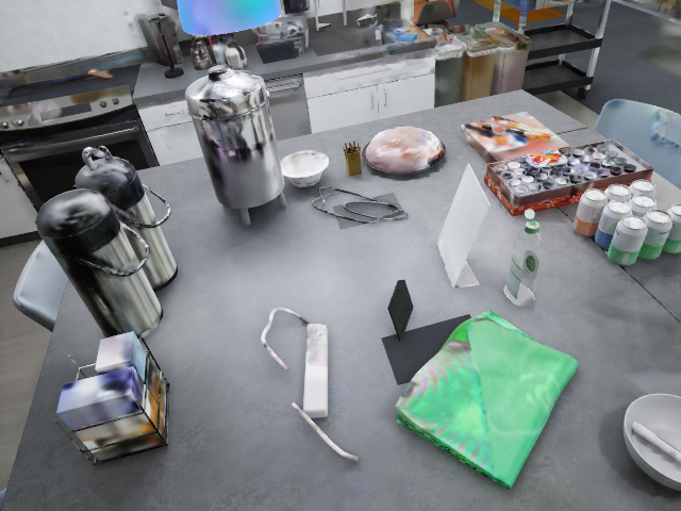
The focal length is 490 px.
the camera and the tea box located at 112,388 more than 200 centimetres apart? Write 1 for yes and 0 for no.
0
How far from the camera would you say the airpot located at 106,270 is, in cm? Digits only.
105.7
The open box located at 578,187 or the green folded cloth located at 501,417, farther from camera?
open box
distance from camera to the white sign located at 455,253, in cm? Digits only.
123.9
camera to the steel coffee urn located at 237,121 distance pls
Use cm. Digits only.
131.2
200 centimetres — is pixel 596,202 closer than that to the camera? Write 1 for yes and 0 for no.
1
